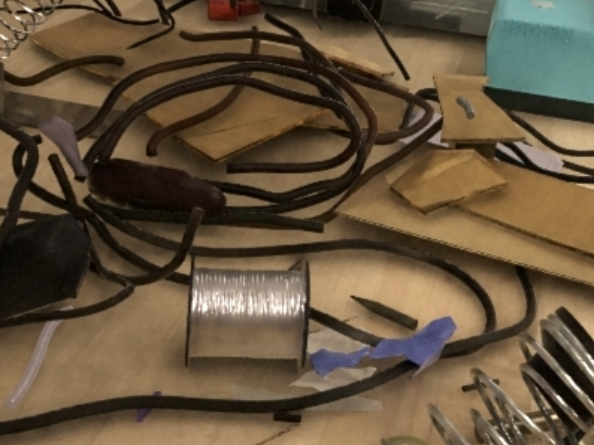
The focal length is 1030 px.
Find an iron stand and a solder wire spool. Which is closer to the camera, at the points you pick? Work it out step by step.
Iron stand: at (21, 109), depth ≈ 73.6 cm
Solder wire spool: at (223, 326), depth ≈ 47.4 cm
Comparison: 47.4 < 73.6
Closer: solder wire spool
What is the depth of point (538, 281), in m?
0.617
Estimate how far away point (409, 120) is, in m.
0.821
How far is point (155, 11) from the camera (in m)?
1.001
